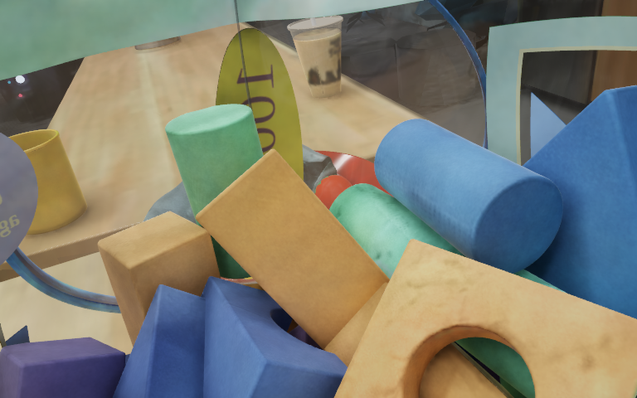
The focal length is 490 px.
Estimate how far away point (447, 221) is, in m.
0.176
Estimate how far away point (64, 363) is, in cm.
17.9
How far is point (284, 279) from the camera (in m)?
0.178
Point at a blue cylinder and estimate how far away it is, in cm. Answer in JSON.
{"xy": [509, 226], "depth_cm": 16.6}
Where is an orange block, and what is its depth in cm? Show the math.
Position in the image: (284, 208)
Opposite edges: (233, 182), (354, 314)
Span in pixels = sqrt((354 - 233)^2 + (314 - 182)^2) = 179 px
Real span ≈ 6.7 cm
Distance from the camera = focal length * real span / span in pixels = 490 * 6.7 / 179 = 18.3 cm
